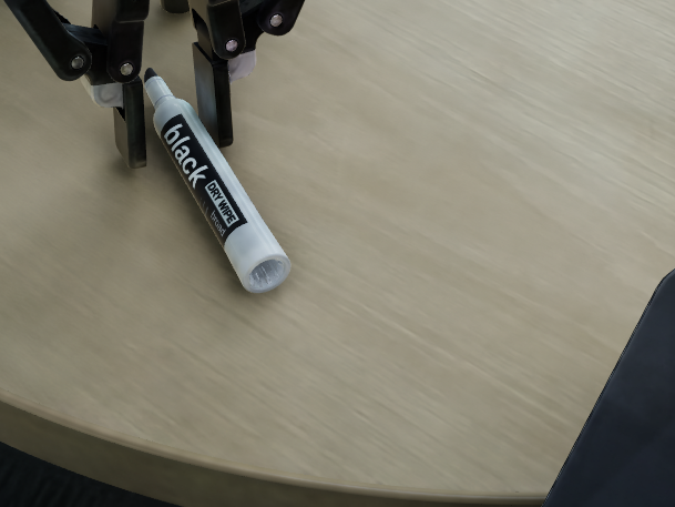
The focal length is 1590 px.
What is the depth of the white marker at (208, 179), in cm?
57.5
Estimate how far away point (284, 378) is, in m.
0.53
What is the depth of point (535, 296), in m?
0.55
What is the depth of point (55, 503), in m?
1.28
